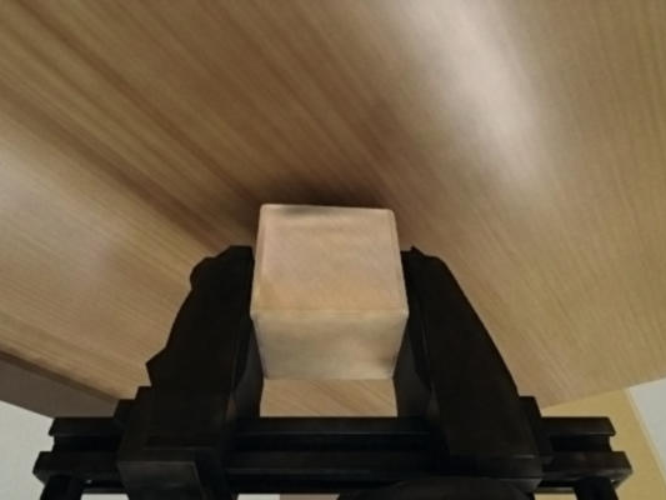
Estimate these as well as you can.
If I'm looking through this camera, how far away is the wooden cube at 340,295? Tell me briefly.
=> Somewhere near 3.7 inches.
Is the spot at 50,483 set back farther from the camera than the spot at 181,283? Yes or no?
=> No
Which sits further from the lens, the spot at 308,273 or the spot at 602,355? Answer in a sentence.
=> The spot at 602,355 lies farther out.
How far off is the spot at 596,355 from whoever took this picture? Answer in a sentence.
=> The camera is 7.5 inches from the spot at 596,355.
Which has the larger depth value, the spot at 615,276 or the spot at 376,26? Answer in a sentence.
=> The spot at 615,276 is the farther one.
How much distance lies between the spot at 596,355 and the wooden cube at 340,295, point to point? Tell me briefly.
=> approx 5.6 inches
